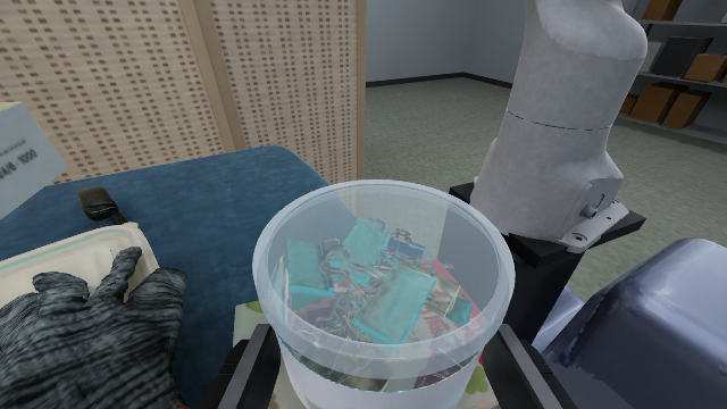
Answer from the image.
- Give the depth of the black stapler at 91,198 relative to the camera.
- Its depth is about 37.2 cm.
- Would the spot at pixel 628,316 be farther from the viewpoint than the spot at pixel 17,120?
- Yep.
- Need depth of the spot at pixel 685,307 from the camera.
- Looks like 27.7 cm.
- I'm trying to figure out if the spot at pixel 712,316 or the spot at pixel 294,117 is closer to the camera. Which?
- It looks like the spot at pixel 712,316 is nearer.
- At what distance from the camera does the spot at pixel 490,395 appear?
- 14.6 cm or so.
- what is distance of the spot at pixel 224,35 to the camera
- Depth: 81.3 cm.
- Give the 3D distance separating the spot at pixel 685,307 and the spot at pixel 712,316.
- About 1.9 cm, straight-line.
